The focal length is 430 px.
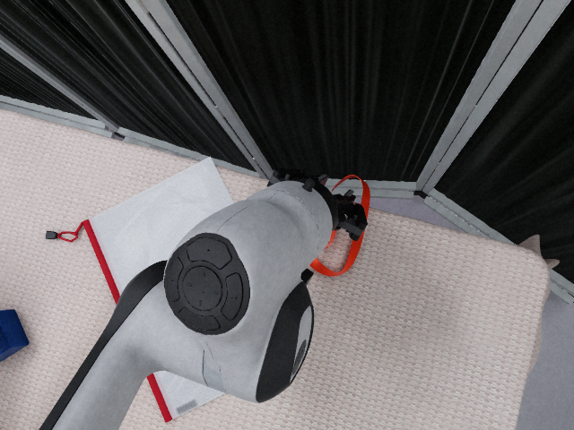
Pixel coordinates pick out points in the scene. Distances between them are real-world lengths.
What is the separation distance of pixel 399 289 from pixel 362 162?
549 mm

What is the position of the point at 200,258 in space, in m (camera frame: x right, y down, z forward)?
(-0.060, 0.030, 0.293)

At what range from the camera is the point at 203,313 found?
0.970 feet

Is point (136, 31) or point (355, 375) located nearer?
point (355, 375)

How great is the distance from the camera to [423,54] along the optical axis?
58.9cm

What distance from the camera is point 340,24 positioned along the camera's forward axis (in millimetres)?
544

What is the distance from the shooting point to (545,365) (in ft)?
3.98

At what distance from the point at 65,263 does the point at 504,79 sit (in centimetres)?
70.9

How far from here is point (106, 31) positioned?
654 millimetres

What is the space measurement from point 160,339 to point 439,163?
2.792 ft

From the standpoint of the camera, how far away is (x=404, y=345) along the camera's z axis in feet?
1.87

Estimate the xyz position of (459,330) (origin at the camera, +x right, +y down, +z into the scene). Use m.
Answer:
(0.229, 0.153, 0.565)

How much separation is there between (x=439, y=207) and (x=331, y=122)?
0.58 m

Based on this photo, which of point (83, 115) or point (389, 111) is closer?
point (389, 111)

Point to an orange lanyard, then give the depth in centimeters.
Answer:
(352, 255), 59.2 centimeters

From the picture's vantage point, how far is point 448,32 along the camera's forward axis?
1.760 ft

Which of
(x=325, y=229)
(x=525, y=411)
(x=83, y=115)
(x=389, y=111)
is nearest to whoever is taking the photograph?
(x=325, y=229)

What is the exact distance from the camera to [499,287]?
567 millimetres
